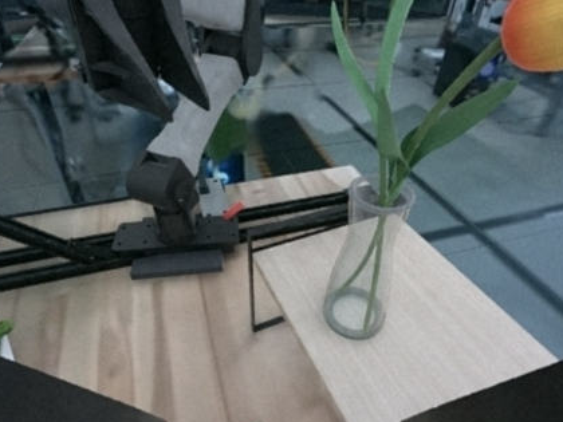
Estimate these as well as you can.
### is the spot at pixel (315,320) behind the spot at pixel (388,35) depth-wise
yes

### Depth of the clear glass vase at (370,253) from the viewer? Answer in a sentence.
The clear glass vase at (370,253) is at a depth of 279 mm.

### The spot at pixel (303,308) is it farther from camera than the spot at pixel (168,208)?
no

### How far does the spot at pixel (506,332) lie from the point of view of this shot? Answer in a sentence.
In this image, the depth of the spot at pixel (506,332) is roughly 343 mm.

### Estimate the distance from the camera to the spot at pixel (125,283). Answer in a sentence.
Seen from the camera, the spot at pixel (125,283) lies at a depth of 569 mm.

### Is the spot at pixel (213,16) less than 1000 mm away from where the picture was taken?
yes

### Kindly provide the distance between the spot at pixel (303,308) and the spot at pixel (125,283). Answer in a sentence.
Measured in 3D, the distance from the spot at pixel (303,308) to the spot at pixel (125,283) is 336 mm.

